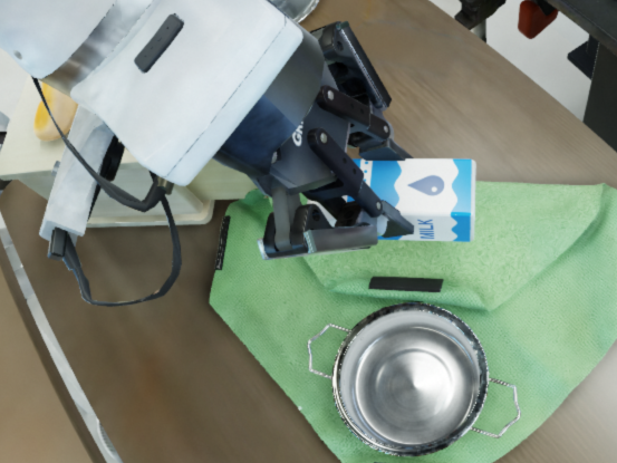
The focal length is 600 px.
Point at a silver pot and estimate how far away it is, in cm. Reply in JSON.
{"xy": [385, 392], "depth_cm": 40.3}
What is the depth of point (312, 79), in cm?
24.7
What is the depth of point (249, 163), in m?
0.259
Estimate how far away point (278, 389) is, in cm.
42.2
